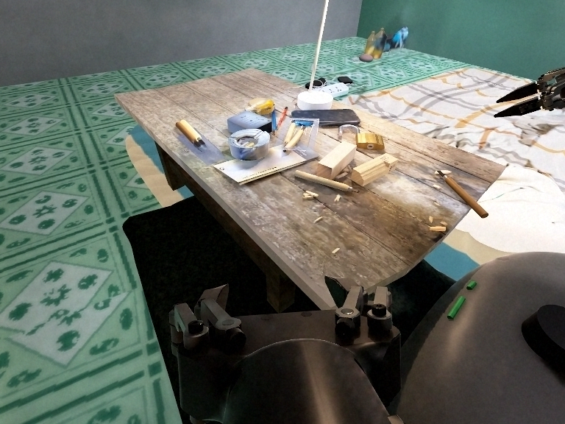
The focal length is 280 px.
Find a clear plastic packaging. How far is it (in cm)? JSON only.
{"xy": [298, 148], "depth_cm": 58.3}
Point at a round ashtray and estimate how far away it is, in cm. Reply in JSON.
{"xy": [251, 143], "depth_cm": 60.0}
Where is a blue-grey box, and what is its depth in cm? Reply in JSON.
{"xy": [249, 116], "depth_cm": 68.4}
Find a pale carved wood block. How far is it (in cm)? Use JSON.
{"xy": [365, 170], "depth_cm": 52.2}
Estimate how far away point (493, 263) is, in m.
0.436
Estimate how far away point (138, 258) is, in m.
0.731
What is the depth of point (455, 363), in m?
0.310
